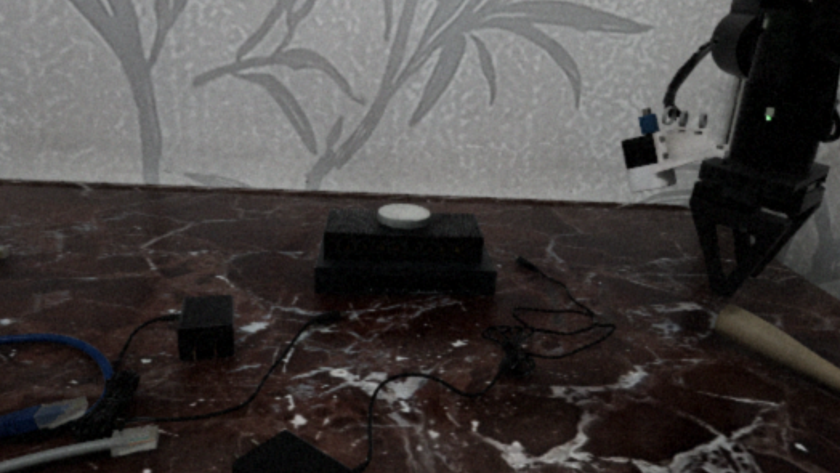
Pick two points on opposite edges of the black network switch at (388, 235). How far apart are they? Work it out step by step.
Physical span ~ 13.9 cm
Edge pixels: (324, 233), (483, 238)
Span in the image = sqrt((483 - 324)**2 + (238 - 233)**2) = 159 px
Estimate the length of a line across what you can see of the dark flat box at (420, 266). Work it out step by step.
Physical span ~ 15.6 cm
Edge pixels: (315, 263), (494, 269)
Span in the image = sqrt((494 - 315)**2 + (269 - 263)**2) = 179 px
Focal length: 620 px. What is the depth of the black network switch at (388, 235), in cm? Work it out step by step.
Distance from the camera = focal length * physical span / span in the image = 620 * 13.9 / 159 = 54.2 cm
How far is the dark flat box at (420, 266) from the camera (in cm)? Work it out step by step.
Distance from the camera = focal length * physical span / span in the image = 620 * 15.6 / 179 = 54.0 cm
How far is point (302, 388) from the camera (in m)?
0.408
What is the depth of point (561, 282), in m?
0.598
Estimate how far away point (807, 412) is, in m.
0.435
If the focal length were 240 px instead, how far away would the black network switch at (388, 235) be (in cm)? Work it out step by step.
Distance from the camera = focal length * physical span / span in the image = 240 * 13.9 / 159 = 21.0 cm
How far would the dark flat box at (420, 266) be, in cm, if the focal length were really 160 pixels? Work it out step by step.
Distance from the camera = focal length * physical span / span in the image = 160 * 15.6 / 179 = 13.9 cm
